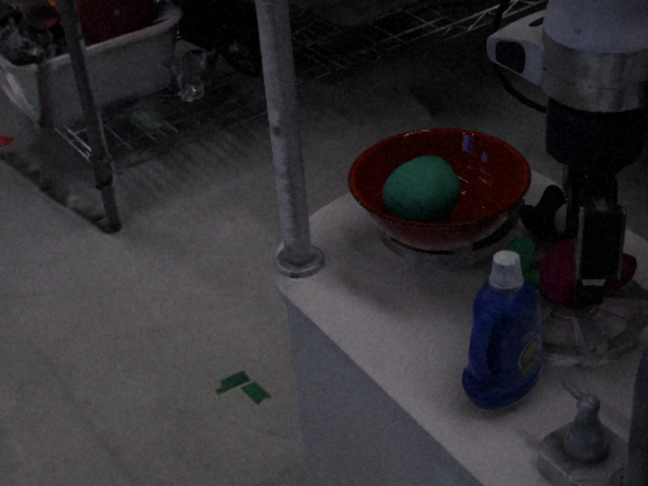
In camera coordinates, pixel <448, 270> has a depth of 42.2 in.
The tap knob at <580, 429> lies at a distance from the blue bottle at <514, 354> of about 3.2 in.
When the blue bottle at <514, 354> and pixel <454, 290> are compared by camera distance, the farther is pixel <454, 290>.
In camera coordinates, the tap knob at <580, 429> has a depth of 33.0 in.
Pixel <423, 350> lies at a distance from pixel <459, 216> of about 6.2 in.
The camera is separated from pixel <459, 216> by 42.9 in.
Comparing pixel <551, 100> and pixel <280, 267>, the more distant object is pixel <280, 267>.
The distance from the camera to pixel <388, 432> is 38.9 in.
